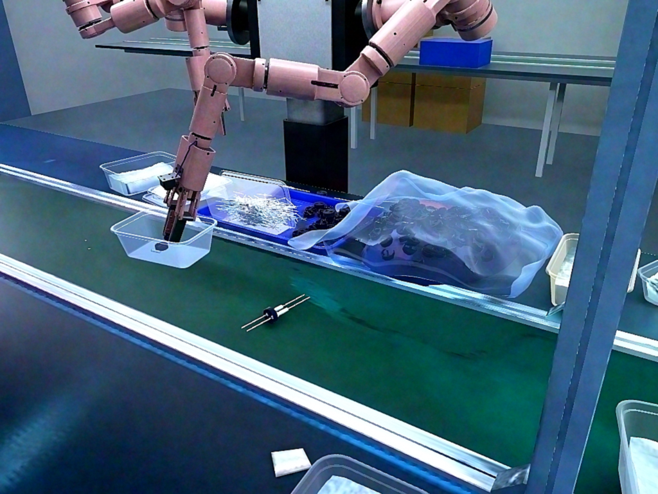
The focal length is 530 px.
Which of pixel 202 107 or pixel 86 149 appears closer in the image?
pixel 202 107

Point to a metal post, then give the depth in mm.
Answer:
[621,177], 374 mm

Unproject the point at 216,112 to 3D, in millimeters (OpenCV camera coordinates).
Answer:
(-205, -246, 976)

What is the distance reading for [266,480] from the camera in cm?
57.7

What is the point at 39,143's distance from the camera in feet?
6.11

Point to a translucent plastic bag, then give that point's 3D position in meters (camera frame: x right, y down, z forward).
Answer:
[399, 222], at (0.117, -0.041, 0.885)

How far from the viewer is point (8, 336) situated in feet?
2.71

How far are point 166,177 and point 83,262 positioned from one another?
0.25 meters

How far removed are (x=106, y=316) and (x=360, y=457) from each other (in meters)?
0.48

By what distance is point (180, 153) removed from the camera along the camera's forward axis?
101.5 centimetres

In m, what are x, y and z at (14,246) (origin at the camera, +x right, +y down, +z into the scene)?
(-0.666, -0.002, 1.130)

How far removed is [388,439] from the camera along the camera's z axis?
61.5cm

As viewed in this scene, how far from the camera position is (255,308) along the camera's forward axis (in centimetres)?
89.7

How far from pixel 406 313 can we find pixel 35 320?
1.974 ft

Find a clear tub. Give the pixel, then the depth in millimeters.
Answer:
(260,213), 1064 millimeters

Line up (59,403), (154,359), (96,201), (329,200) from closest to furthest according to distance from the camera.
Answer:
(59,403), (154,359), (329,200), (96,201)

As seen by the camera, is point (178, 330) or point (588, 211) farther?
point (178, 330)

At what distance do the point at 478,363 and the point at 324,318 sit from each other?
0.25 meters

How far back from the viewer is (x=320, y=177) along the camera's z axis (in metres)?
1.47

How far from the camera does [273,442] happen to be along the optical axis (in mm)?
624
